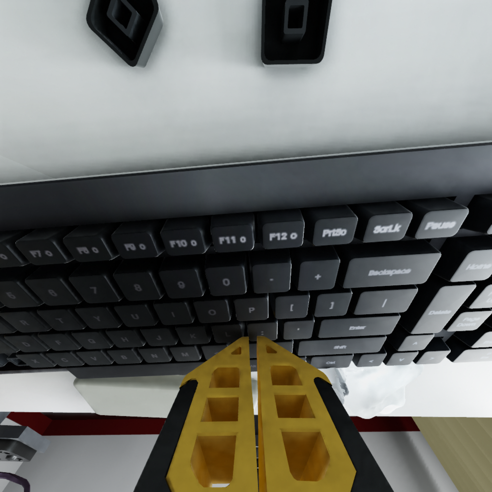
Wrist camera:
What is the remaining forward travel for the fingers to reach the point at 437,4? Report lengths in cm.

1.6 centimeters.

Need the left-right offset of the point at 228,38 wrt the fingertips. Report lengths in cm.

0.9 centimeters left.

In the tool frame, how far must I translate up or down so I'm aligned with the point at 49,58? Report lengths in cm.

11.7 centimeters up.

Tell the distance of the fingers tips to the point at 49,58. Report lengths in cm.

13.5 centimeters.

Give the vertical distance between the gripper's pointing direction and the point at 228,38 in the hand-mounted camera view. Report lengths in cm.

12.1 centimeters up.

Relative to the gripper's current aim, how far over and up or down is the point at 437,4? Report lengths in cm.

5.2 centimeters right, 12.8 centimeters up.

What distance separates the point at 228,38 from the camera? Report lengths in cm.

5.3 centimeters.

